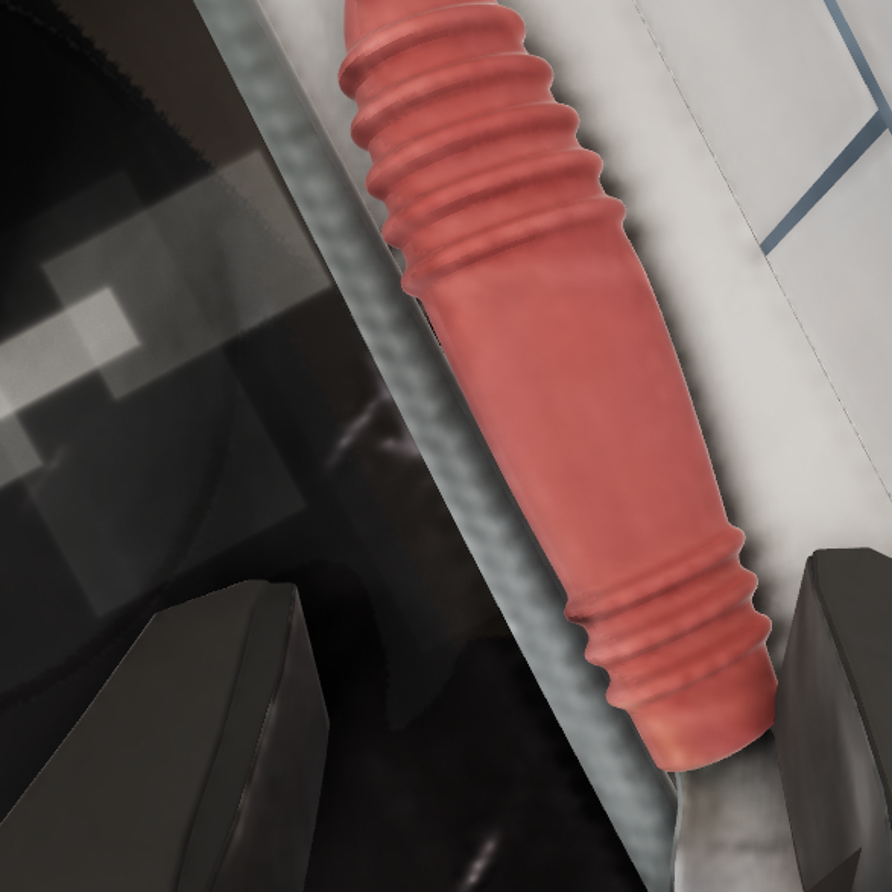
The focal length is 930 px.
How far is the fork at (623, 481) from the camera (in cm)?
9.6
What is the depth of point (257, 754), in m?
0.069
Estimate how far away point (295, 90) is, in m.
0.097
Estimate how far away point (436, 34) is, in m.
0.087
